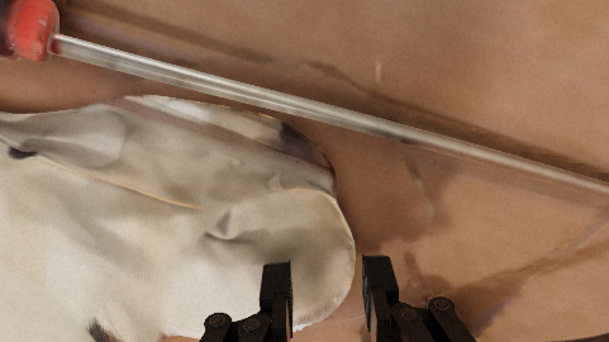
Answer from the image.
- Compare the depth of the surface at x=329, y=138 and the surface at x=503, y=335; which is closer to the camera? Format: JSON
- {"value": "surface at x=329, y=138"}
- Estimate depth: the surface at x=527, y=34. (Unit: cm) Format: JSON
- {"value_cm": 15.6}
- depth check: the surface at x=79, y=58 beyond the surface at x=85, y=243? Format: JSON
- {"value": false}
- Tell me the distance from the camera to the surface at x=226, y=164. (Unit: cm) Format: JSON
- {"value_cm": 17.0}
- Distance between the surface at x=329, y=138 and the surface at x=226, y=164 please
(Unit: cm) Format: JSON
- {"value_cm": 3.4}
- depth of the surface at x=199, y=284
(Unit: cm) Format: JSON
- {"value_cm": 19.1}
